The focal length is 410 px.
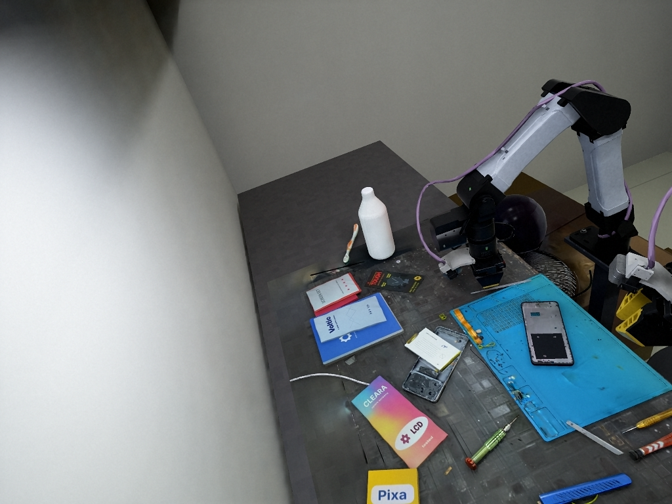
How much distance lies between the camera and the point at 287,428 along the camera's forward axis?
82.8 cm

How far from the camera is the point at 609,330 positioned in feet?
3.600

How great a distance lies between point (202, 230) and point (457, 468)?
69.6 cm

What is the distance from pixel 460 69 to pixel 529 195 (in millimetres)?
700

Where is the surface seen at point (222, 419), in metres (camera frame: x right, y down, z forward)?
(-0.162, 0.238, 0.585)

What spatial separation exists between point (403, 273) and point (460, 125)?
4.356ft

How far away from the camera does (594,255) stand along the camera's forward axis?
96.6 cm

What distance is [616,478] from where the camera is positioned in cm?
61.0

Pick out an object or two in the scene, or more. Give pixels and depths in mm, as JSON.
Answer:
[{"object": "multicolored screen package", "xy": [384, 407], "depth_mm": 798}, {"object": "gray phone back housing", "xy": [424, 373], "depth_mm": 841}, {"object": "blue notebook", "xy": [350, 341], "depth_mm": 949}, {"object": "white phone battery", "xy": [430, 351], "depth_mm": 869}, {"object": "blue silicone repair mat", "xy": [617, 377], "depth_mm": 733}]

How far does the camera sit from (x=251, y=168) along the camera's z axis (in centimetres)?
193.8

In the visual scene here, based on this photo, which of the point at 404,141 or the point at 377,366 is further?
the point at 404,141

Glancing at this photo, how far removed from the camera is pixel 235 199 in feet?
5.956

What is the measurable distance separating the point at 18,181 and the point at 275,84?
158.1 centimetres

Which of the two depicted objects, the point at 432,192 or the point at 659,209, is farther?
the point at 432,192

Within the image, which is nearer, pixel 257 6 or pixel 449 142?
pixel 257 6

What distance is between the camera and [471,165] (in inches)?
89.17

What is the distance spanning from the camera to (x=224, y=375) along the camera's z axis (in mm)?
673

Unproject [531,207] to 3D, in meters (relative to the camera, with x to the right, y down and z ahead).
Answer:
(0.641, -0.145, 1.347)
